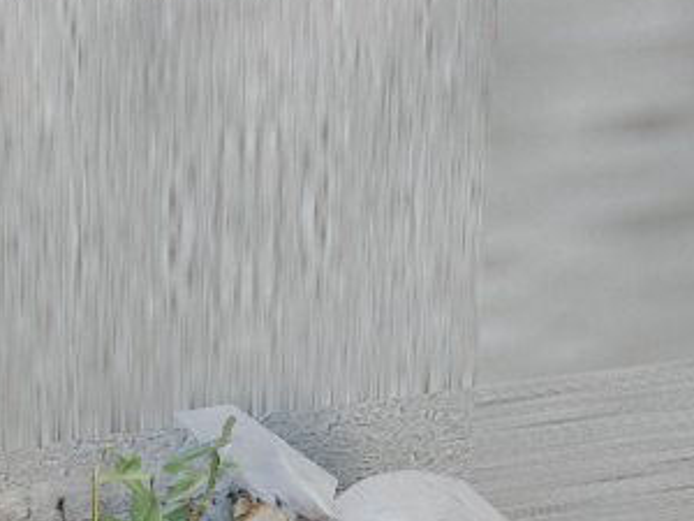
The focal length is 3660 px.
Need depth of the spot at pixel (x=241, y=471) from the camera.
Roughly 449 centimetres
Need depth of the spot at pixel (x=248, y=443) from the camera.
Roughly 442 centimetres
Need depth of the spot at pixel (x=200, y=434) from the camera.
Roughly 448 centimetres
Need depth of the spot at pixel (x=197, y=485) from the camera.
Roughly 447 centimetres
Need depth of the spot at pixel (x=130, y=512) from the camera.
Roughly 449 centimetres
Need depth of the spot at pixel (x=320, y=492) from the camera.
Roughly 441 centimetres
Estimate the camera's range to the spot at pixel (x=151, y=517).
Roughly 438 centimetres
Let me check the distance from the spot at pixel (x=197, y=485) to the spot at pixel (x=241, y=471).
Roughly 6 centimetres
